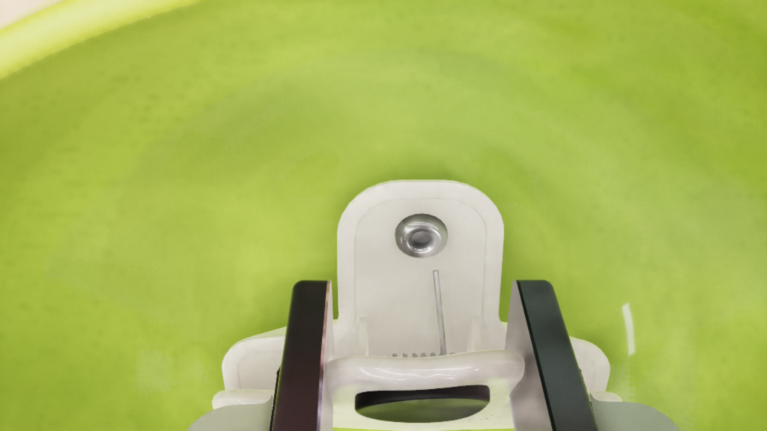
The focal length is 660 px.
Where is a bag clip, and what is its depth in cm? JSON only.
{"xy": [400, 325], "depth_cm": 14.4}
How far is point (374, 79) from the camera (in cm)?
13.3
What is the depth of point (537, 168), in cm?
14.9
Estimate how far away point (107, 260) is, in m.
0.142
